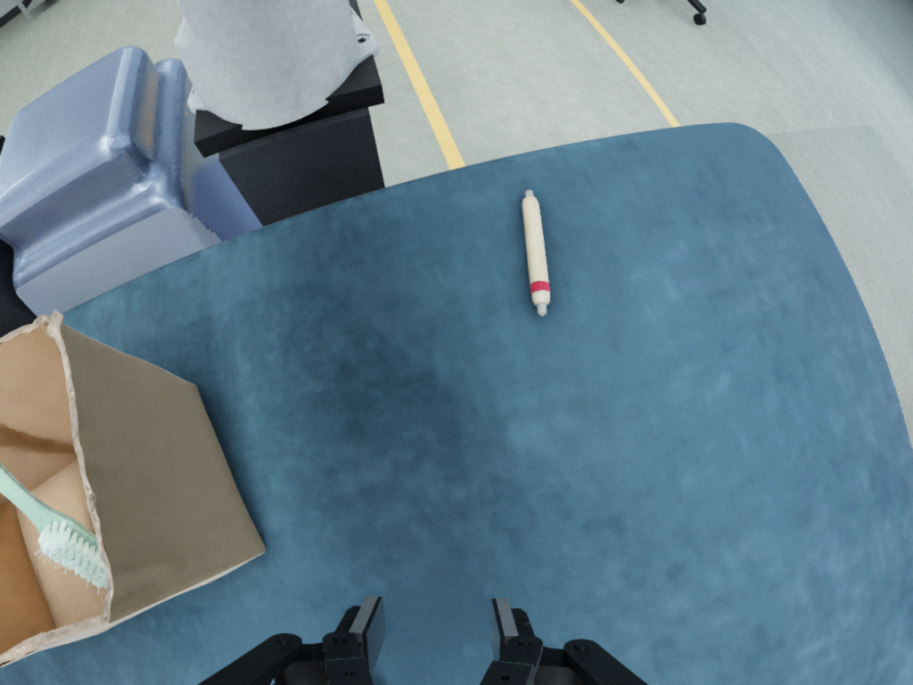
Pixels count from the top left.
1. fingertips to the beige pen-like stick at column 536, row 289, forward component along the gripper's axis only?
(a) 7.4 centimetres (b) 11.6 centimetres
(b)
2. fingertips to the light green brush at column 83, row 550, forward component along the gripper's axis only?
(a) 6.5 centimetres (b) 3.7 centimetres
(b)
3. fingertips to the point at column 595, row 463, forward component along the gripper's axis only?
(a) 10.7 centimetres (b) 20.3 centimetres (c) 2.9 centimetres (d) 5.6 centimetres
(a)
4. fingertips to the point at column 710, row 169, forward component along the gripper's axis only?
(a) 28.0 centimetres (b) 15.1 centimetres (c) 4.4 centimetres (d) 8.1 centimetres
(b)
5. fingertips to the point at column 151, row 396, forward component along the gripper's axis only?
(a) 6.2 centimetres (b) 3.4 centimetres (c) 11.4 centimetres
(b)
6. sideways offset the beige pen-like stick at column 536, row 289 vs gripper
(a) 6.1 centimetres left (b) 6.1 centimetres right
(b)
7. Should the hand be moved left or right to match up with the light green brush at column 83, row 550?
(a) left (b) right
(a)
